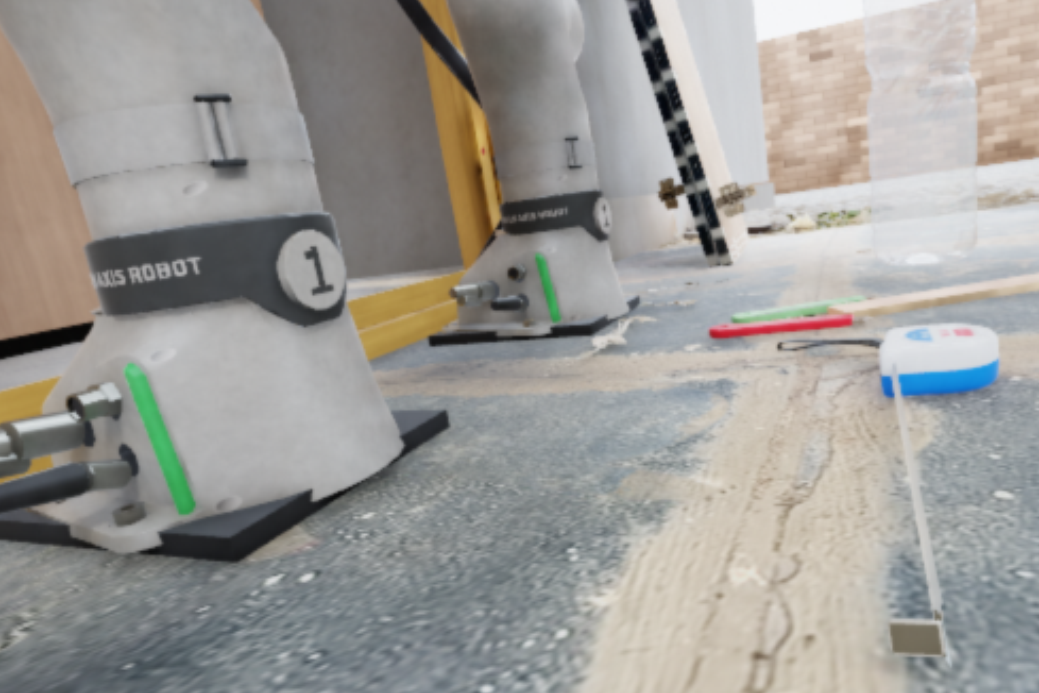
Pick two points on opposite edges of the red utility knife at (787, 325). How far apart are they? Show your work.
Real size ≈ 13.5 cm
Opposite edges: (709, 332), (872, 318)
Apparent size = √((872 − 709)² + (332 − 318)²) = 164 px
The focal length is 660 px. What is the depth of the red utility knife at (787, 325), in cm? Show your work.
Depth = focal length × real size / apparent size = 660 × 13.5 / 164 = 54.3 cm
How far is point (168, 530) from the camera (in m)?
0.304
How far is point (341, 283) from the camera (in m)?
0.354
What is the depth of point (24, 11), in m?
0.270
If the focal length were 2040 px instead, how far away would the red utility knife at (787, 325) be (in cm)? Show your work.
Depth = focal length × real size / apparent size = 2040 × 13.5 / 164 = 167.9 cm
